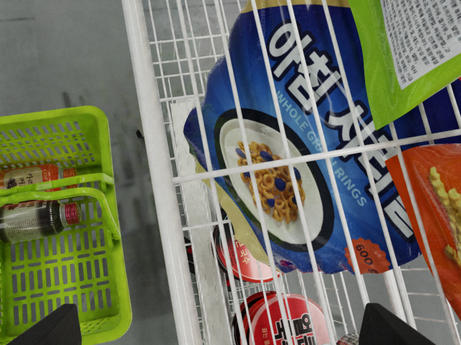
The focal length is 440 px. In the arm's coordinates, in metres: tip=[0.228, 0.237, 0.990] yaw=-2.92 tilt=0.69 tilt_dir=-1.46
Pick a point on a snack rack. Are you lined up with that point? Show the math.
Snack rack: at (169, 213)
Where the gripper would land if lowered straight down: (179, 282)
Gap right in the image ≈ -0.017 m
Gap up in the image ≈ 0.045 m
Image right, in the arm's axes = (cos(yaw), sin(yaw)) = (cos(-2.92), sin(-2.92)) = (-0.976, -0.220)
Image up, in the arm's axes = (-sin(yaw), cos(yaw)) = (0.220, -0.976)
Move = gap right · image right + gap up · image up = -0.017 · (-0.976, -0.220) + 0.045 · (0.220, -0.976) = (0.026, -0.040) m
Goal = tip + move = (0.228, 0.237) + (0.026, -0.040) = (0.254, 0.197) m
Distance to move = √(0.026² + (-0.040)²) = 0.048 m
Lined up (within 0.02 m)? 0.048 ≥ 0.02, so no
